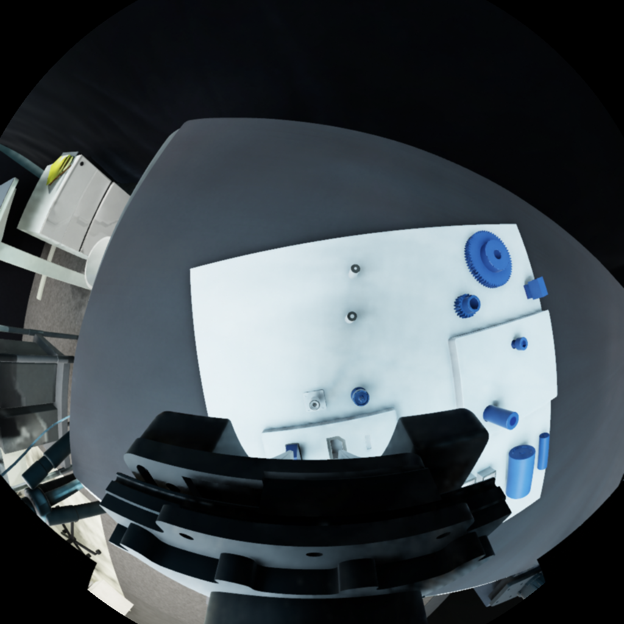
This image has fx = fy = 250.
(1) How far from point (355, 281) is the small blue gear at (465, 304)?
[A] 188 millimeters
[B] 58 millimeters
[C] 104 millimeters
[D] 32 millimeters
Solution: [C] 104 millimeters
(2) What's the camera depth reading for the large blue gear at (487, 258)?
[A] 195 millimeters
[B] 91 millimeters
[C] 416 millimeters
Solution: [A] 195 millimeters
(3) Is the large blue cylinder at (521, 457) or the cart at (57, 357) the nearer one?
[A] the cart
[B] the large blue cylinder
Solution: [B] the large blue cylinder
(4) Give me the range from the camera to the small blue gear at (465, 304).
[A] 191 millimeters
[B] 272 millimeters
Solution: [A] 191 millimeters
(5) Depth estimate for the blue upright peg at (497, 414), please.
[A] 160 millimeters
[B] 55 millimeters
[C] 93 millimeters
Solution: [A] 160 millimeters
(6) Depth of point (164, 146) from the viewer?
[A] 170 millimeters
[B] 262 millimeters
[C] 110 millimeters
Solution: [B] 262 millimeters
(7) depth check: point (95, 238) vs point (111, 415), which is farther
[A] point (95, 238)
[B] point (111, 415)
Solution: [A] point (95, 238)
